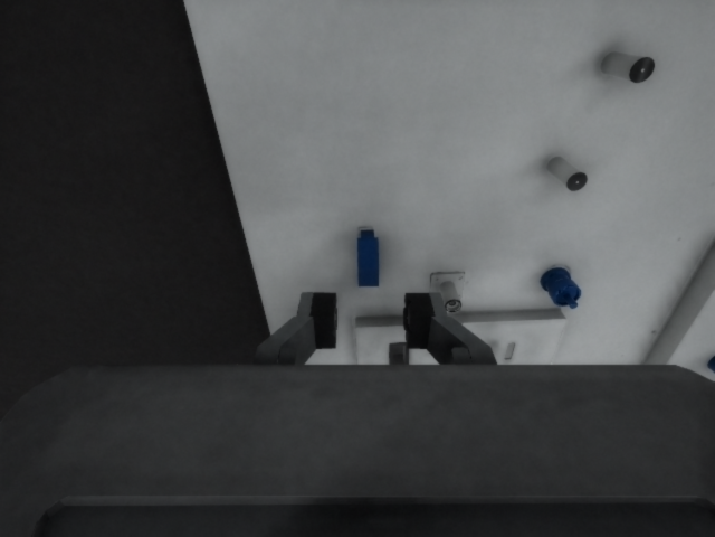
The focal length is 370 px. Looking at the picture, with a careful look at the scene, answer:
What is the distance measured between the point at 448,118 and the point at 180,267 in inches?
6.08

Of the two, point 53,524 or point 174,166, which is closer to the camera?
point 53,524

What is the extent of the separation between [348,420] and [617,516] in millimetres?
62

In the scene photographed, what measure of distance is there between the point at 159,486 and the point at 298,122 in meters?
0.129

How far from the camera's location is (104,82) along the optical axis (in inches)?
5.88

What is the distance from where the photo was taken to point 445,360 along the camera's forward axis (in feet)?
0.467

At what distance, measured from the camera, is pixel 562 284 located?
0.184m

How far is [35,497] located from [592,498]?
0.121 meters

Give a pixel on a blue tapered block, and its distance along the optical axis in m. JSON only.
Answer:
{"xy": [368, 241], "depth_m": 0.169}

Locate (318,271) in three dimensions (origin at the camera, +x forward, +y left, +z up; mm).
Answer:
(194, 20, -1)

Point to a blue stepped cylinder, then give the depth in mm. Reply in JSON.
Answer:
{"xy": [554, 278], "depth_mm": 190}

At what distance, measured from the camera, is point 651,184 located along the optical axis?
16.7 centimetres

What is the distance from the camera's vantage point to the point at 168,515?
8.0cm

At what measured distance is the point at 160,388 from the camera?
0.104 metres

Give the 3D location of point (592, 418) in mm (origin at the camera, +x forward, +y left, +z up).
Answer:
(96, -61, -39)

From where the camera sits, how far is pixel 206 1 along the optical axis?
0.128 metres

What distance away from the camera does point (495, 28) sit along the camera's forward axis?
0.133 meters

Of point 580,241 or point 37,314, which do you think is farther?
point 37,314

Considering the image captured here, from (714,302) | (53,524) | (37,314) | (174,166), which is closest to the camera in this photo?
(53,524)
